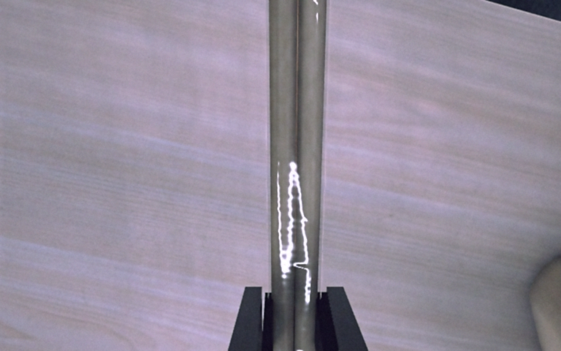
From where the picture was taken, the surface at (101, 290) is about 29 centimetres away.
Seen from the camera, of the surface at (138, 78) and the surface at (163, 311) the further one is the surface at (163, 311).
Seen from the camera, the surface at (12, 63) lies at a depth of 24 centimetres.
The estimated depth of the surface at (100, 159) from the camera is 26 centimetres.
In the real scene, the surface at (468, 149) and the surface at (101, 290) are separated by 23 centimetres, point to point.
